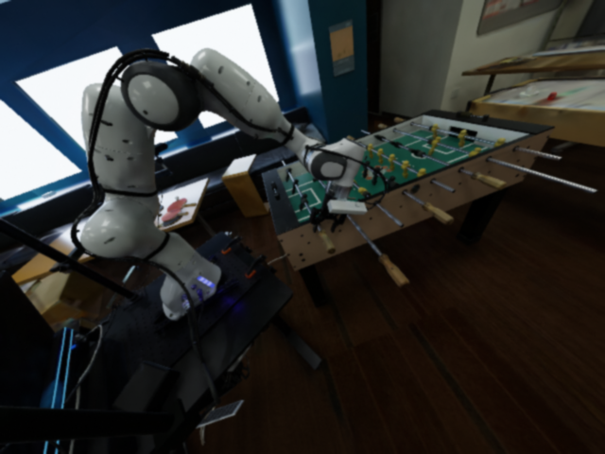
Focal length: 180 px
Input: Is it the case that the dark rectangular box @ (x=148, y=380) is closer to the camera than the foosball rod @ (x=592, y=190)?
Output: yes
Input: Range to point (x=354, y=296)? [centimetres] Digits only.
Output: 139.0
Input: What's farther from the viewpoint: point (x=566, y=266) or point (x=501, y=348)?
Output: point (x=566, y=266)
